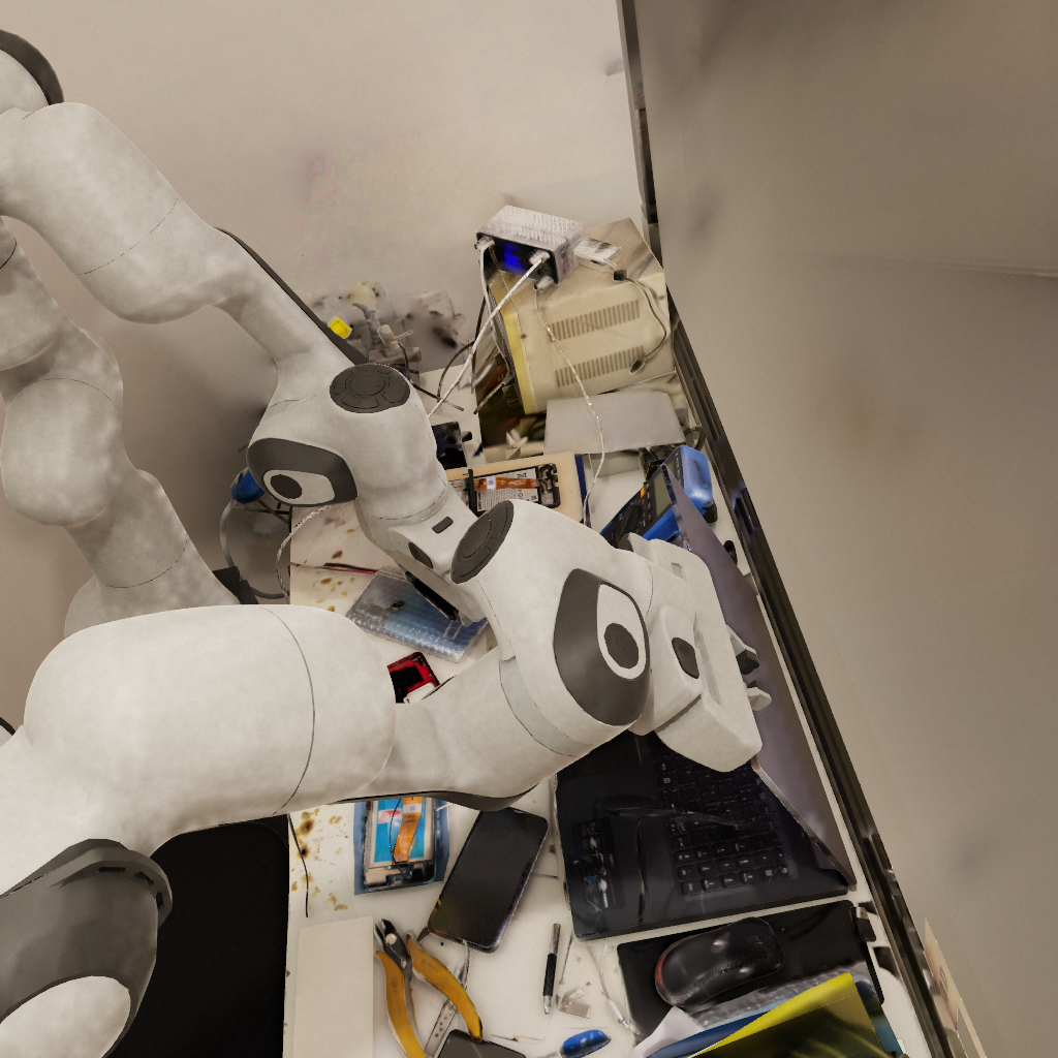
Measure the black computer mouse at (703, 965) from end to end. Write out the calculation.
Real span ≈ 11.4 cm
Edges: (656, 985), (775, 936)
Span in pixels = sqrt((775 - 656)^2 + (985 - 936)^2) = 129 px
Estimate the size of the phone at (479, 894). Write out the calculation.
Real span ≈ 14.5 cm
Edges: (459, 944), (516, 808)
Span in pixels = sqrt((516 - 459)^2 + (944 - 808)^2) = 147 px
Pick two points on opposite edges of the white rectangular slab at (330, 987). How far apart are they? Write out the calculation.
Real span ≈ 7.3 cm
Edges: (296, 987), (372, 987)
Span in pixels = 372 - 296 = 76 px
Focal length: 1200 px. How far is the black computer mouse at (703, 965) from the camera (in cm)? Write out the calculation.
Distance = focal length * real span / span in pixels = 1200 * 11.4 / 129 = 106.0 cm
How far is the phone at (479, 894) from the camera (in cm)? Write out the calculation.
Distance = focal length * real span / span in pixels = 1200 * 14.5 / 147 = 118.4 cm
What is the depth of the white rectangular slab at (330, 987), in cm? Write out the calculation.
Distance = focal length * real span / span in pixels = 1200 * 7.3 / 76 = 115.3 cm
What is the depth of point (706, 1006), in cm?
103.5
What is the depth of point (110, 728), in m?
0.523
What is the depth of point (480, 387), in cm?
161.9
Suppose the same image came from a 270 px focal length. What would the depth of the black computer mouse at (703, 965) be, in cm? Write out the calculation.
Distance = focal length * real span / span in pixels = 270 * 11.4 / 129 = 23.9 cm
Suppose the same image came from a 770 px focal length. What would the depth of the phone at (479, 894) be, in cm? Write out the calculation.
Distance = focal length * real span / span in pixels = 770 * 14.5 / 147 = 76.0 cm
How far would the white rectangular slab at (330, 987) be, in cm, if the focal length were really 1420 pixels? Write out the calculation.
Distance = focal length * real span / span in pixels = 1420 * 7.3 / 76 = 136.4 cm
